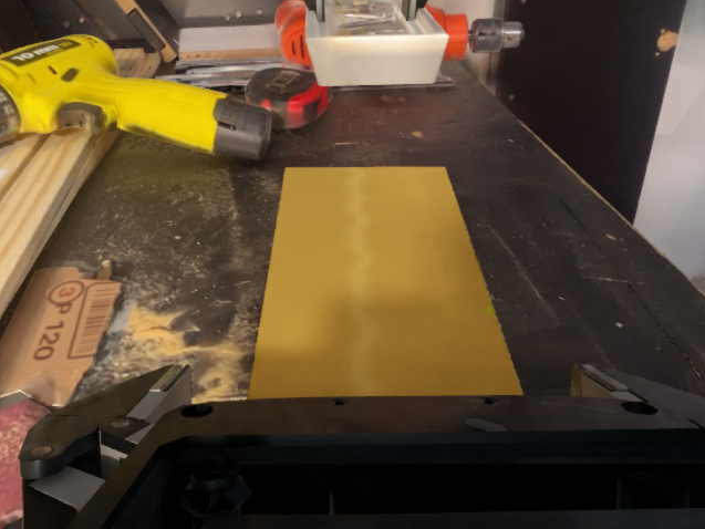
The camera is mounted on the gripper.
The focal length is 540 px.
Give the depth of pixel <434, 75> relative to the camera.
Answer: 31.1 cm
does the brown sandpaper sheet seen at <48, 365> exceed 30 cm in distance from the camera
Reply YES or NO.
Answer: NO
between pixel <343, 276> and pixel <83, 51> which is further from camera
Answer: pixel <83, 51>
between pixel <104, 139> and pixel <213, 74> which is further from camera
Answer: pixel <213, 74>
